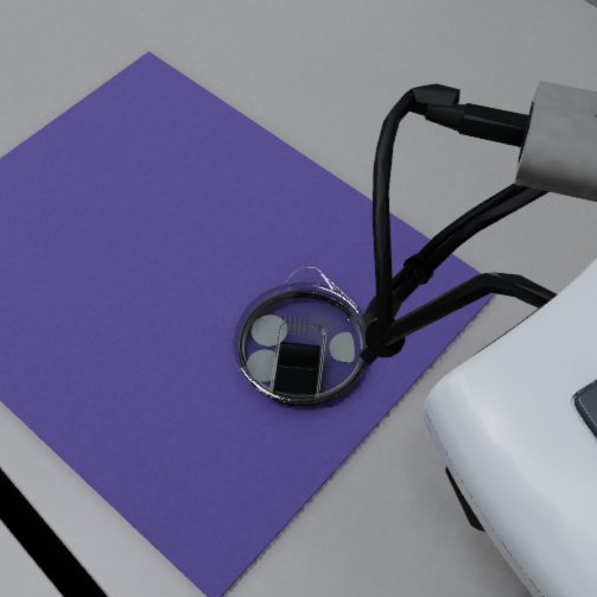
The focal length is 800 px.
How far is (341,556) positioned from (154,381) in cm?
15.0

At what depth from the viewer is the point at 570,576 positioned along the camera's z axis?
0.157 meters

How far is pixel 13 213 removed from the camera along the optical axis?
54.9 cm

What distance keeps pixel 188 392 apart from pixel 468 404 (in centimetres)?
31.6

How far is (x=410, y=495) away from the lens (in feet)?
1.447

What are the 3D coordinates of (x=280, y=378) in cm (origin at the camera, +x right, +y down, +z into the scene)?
(-1.0, 4.6, 46.5)

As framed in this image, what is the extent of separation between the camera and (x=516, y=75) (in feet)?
2.017

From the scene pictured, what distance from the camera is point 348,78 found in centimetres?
61.6

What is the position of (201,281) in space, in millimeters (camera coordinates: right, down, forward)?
(-62, -10, 517)

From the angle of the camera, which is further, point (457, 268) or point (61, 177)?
point (61, 177)

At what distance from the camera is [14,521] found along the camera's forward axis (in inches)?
21.73

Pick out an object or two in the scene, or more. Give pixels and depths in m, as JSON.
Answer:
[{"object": "clear mug lid", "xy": [310, 348], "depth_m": 0.475}]

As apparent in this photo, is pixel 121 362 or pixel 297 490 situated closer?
pixel 297 490

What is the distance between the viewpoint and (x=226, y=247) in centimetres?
53.1

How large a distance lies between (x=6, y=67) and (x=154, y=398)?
0.312 metres

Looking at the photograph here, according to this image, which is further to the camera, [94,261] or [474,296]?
[94,261]

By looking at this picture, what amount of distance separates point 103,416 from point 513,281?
310mm

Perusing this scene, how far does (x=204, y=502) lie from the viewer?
1.439 ft
